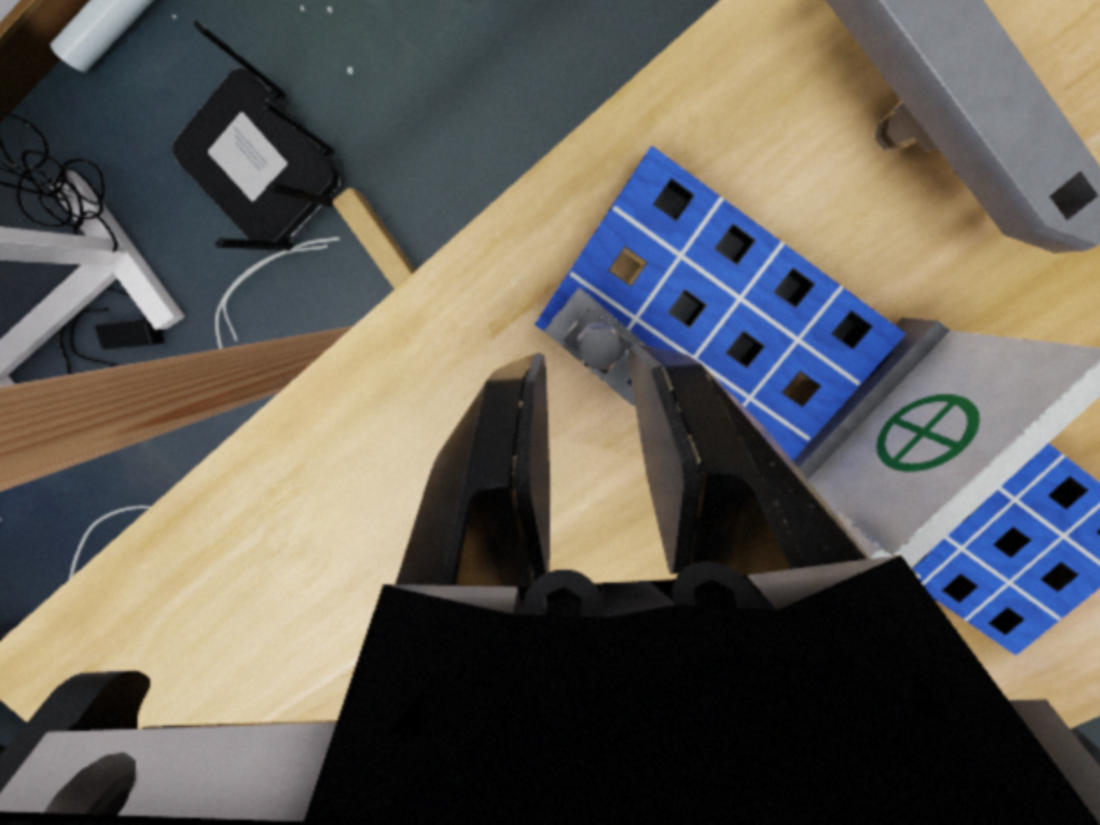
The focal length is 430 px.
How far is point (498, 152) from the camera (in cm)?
74.0
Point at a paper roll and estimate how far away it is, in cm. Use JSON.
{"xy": [84, 29], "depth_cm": 68.9}
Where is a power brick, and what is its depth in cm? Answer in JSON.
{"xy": [131, 335], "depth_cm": 82.3}
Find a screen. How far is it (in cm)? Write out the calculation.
Pixel: (952, 411)
Edges: (895, 345), (1012, 473)
Span in pixels = sqrt((1012 - 895)**2 + (473 - 345)**2) = 173 px
True span ~ 4.7 cm
Distance from the camera = focal length * true span / span in pixels = 430 * 4.7 / 173 = 11.7 cm
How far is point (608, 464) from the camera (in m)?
0.152
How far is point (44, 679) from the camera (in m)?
0.191
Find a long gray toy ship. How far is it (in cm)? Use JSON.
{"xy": [956, 35], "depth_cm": 9.2}
